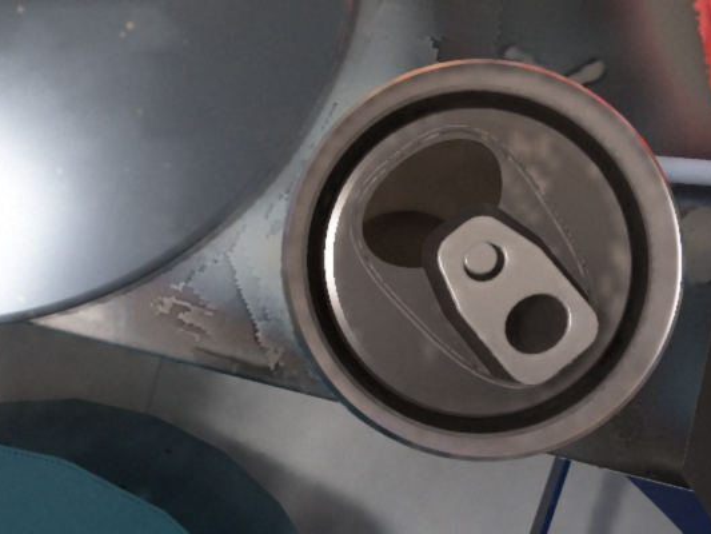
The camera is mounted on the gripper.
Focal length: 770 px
[request] Which one is closer up, point [690, 31] or point [572, 223]?
[reply] Point [572, 223]
[request] quick check: point [663, 449] or the silver can near [488, 299] closer to cam?
[reply] The silver can near [488, 299]
[request] Which of point [568, 259] and point [70, 164] is the camera farther from?
[reply] Point [70, 164]
[request] Are the camera and point [522, 87] separated by more than 8 inches? (yes/no)
[reply] No
